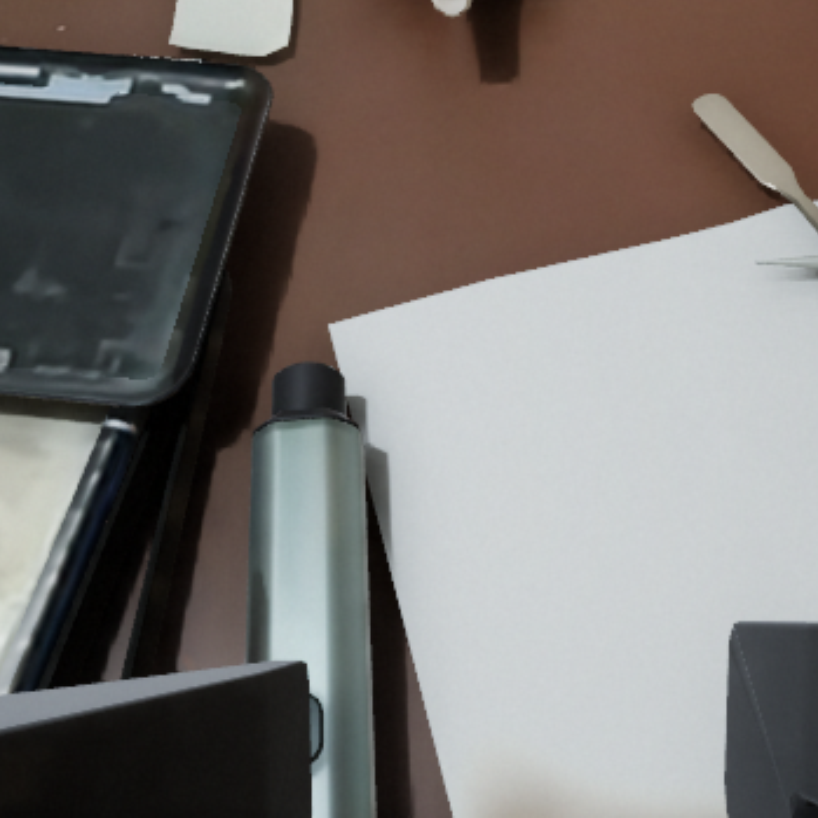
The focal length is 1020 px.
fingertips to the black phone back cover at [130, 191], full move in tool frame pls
The fingertips need to go 0.063 m to the left, 0.044 m up and 0.109 m forward.

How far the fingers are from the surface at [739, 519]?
It measures 0.091 m.

